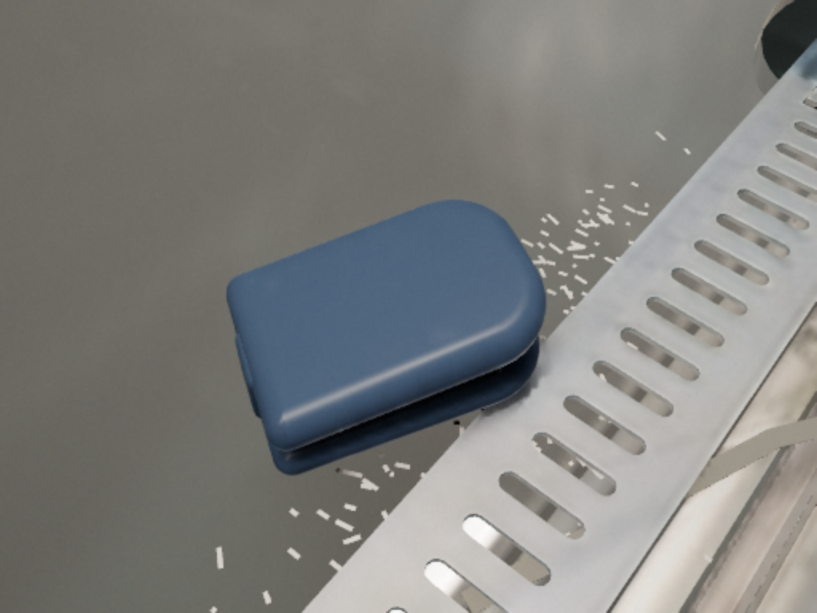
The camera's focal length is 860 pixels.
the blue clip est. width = 2.3 in
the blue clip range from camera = 6.5 in
